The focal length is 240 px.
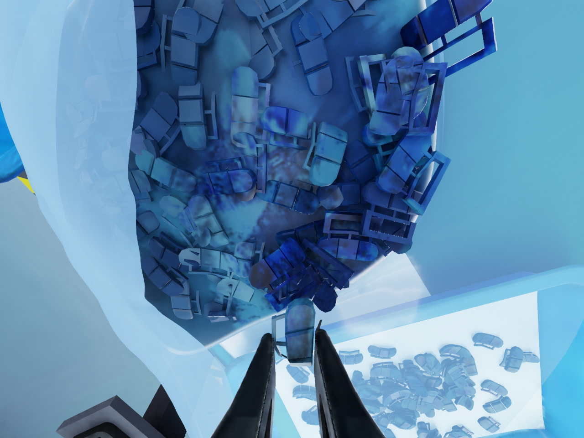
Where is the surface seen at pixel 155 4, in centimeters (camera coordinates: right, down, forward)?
(-5.0, -7.9, 9.0)

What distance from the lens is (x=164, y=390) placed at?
40.7cm

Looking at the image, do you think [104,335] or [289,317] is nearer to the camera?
[289,317]

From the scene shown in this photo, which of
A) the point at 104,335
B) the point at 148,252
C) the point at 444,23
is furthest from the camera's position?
the point at 104,335

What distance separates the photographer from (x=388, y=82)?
0.090 m

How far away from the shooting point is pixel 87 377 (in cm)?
129.3

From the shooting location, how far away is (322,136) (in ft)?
0.319

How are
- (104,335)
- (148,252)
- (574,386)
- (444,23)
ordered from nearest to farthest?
(444,23) < (148,252) < (574,386) < (104,335)

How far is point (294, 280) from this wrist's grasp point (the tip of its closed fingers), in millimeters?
28

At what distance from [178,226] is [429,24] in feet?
0.423

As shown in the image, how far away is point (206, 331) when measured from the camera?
0.478 feet

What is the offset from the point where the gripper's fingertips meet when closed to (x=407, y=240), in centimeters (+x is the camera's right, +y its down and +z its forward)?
(5.0, -3.8, 1.3)

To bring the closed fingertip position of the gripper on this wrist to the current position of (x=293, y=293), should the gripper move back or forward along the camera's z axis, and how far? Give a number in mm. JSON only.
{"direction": "forward", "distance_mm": 30}

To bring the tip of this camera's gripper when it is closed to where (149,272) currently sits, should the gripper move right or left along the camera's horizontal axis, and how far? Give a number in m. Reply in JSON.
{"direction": "left", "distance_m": 0.075}

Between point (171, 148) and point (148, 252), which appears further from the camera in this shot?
point (148, 252)

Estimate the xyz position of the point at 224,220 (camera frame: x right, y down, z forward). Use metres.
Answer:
(-0.032, 0.001, 0.115)

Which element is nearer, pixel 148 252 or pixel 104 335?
pixel 148 252

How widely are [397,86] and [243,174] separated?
68 mm

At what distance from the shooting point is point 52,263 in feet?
3.501

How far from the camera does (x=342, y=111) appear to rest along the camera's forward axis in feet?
0.326

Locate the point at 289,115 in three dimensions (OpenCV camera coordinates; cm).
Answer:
(-0.1, -4.1, 9.7)

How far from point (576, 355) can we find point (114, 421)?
48.9 centimetres

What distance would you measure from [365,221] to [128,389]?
5.829 feet

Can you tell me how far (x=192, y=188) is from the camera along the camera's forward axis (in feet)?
0.359

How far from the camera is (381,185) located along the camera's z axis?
0.092 m

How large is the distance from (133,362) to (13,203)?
2.931 ft

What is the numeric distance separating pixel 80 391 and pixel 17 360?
13.74 inches
